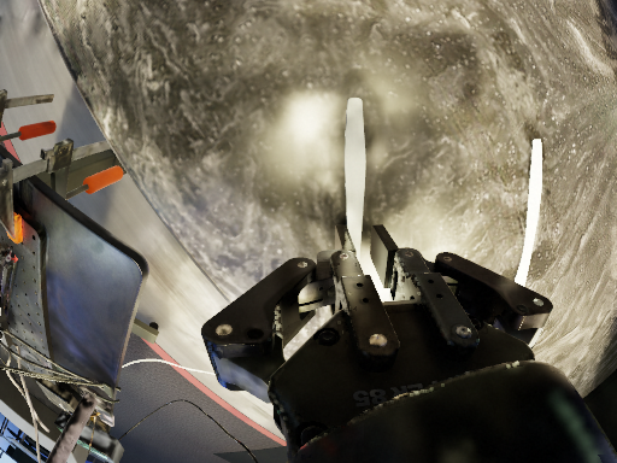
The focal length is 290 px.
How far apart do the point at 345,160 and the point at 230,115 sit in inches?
2.63

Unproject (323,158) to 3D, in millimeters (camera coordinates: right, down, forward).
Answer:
(8, -40, 152)

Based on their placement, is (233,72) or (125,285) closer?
(233,72)

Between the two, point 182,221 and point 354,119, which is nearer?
point 354,119

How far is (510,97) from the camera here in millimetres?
133

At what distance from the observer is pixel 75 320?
0.293 metres

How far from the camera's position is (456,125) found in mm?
143

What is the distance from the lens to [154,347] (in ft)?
4.457

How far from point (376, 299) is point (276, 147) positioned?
99mm

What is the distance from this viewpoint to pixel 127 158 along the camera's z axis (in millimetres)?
149

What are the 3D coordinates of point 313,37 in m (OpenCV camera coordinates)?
(0.003, -0.101, 0.125)

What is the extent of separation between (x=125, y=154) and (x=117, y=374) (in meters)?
0.380

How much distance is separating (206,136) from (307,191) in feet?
0.214

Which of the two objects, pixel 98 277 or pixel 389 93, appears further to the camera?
pixel 98 277

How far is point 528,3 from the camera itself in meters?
0.103

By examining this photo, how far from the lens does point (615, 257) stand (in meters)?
0.184

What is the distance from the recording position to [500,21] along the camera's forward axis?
0.113 metres
